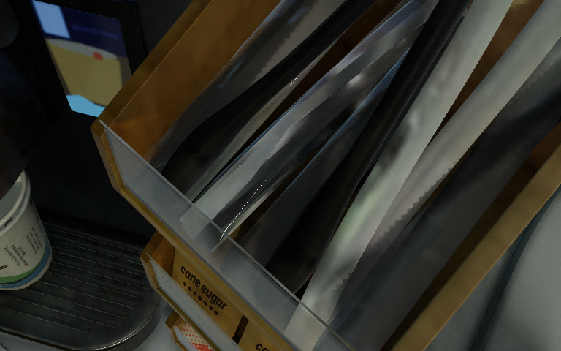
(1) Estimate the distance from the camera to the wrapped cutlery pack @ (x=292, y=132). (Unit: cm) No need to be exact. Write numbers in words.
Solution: twenty-five centimetres
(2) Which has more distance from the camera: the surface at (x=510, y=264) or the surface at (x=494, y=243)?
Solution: the surface at (x=510, y=264)
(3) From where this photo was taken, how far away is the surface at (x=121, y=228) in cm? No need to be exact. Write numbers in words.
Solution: fifty-two centimetres
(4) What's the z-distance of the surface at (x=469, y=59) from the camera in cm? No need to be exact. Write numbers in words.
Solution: twenty-two centimetres
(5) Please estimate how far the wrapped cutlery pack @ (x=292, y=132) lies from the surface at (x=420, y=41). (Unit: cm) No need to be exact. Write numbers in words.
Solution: seven centimetres
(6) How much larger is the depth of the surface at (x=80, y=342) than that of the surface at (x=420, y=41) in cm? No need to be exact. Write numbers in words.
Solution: twenty-five centimetres
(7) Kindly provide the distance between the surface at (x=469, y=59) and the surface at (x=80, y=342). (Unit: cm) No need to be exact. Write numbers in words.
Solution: forty centimetres
